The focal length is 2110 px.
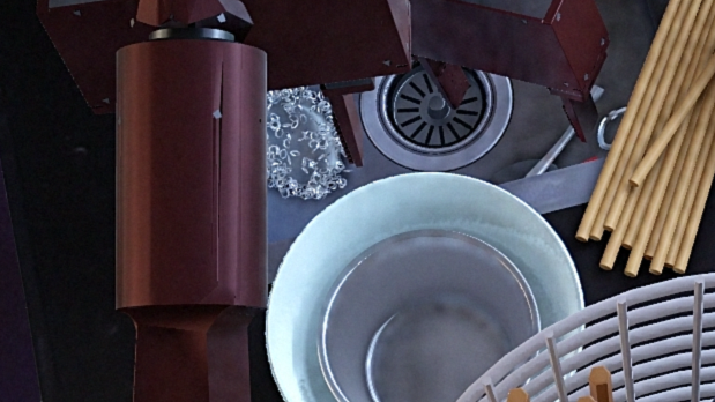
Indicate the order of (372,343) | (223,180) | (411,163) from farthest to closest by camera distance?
(411,163) → (372,343) → (223,180)

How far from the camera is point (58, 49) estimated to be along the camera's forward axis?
1.015 m

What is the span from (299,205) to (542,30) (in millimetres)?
318

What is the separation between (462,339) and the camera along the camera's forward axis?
1275 millimetres

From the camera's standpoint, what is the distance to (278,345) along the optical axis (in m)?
1.201

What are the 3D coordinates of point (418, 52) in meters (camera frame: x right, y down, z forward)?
(0.040, -0.097, 1.380)

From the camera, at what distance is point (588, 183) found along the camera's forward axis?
1307 millimetres

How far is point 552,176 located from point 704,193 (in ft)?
0.310

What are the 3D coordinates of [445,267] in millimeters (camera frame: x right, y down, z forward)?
(52, 39, 1255)

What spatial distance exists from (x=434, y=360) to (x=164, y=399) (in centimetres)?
46.2

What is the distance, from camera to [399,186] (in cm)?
122.2

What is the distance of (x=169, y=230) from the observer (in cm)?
81.5

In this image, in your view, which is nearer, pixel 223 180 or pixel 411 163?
pixel 223 180

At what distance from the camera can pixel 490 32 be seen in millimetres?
1306

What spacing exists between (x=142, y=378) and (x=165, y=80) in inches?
4.58

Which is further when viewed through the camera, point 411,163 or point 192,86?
point 411,163

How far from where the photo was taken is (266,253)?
83.9cm
